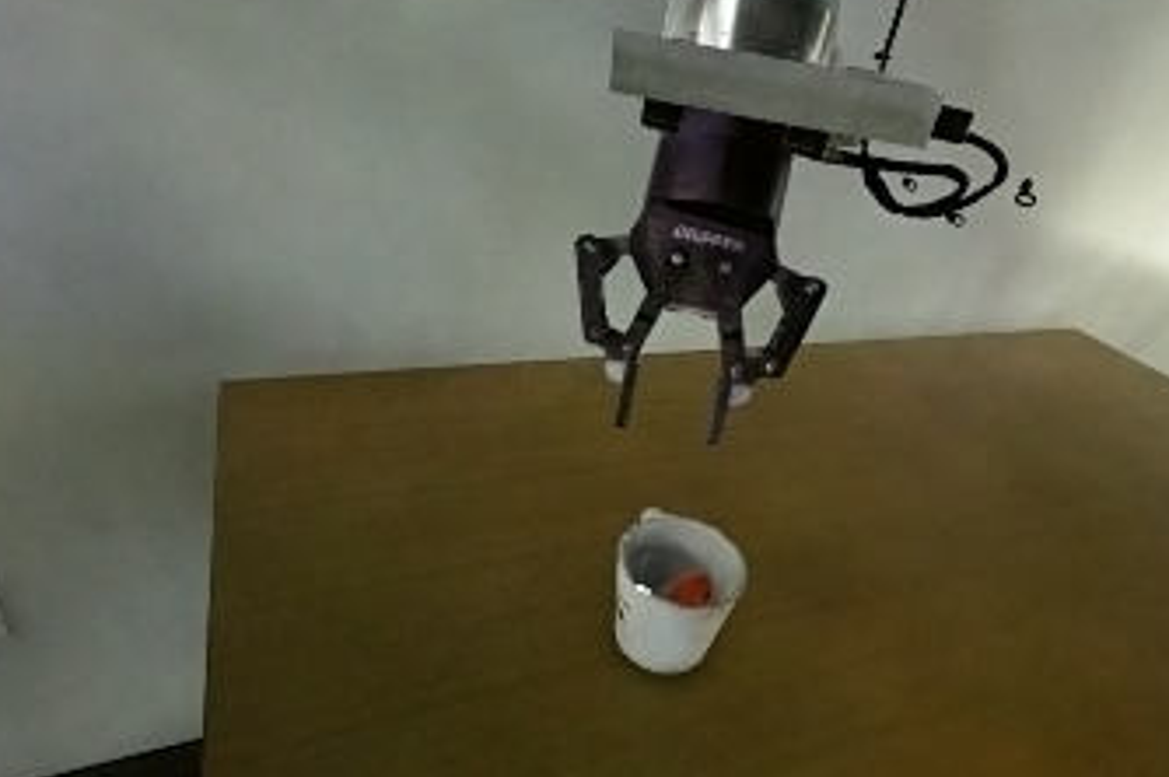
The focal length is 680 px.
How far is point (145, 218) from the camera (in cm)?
63.2
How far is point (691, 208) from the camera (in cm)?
34.6
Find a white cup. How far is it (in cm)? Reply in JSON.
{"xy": [663, 558], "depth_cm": 54.8}
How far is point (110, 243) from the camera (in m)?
0.632
